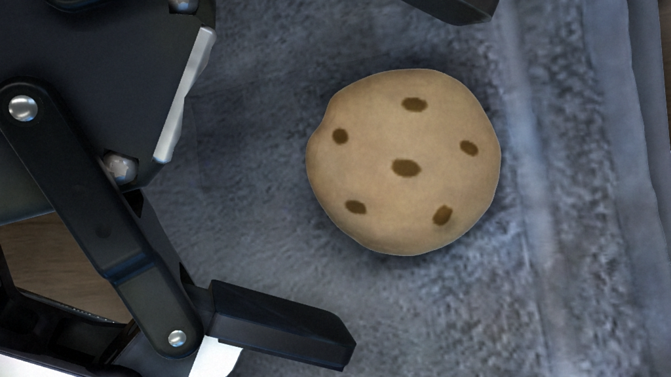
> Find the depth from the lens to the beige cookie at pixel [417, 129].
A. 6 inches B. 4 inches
A
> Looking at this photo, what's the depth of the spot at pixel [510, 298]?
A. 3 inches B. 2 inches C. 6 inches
C
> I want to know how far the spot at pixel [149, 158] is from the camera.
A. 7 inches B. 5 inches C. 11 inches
B
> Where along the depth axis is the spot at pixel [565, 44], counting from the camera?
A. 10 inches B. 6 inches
B
